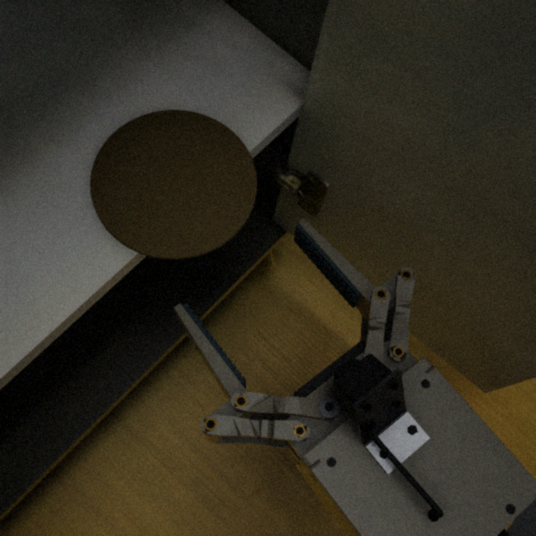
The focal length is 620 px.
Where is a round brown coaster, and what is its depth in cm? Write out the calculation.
Pixel: (203, 202)
Opposite edges: (90, 184), (257, 184)
Apparent span = 257 - 90 = 167 px
True span ≈ 9.9 cm
Distance from the camera = focal length × true span / apparent span = 620 × 9.9 / 167 = 36.8 cm
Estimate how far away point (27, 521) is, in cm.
59.7
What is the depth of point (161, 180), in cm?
37.5
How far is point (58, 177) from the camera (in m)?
0.374
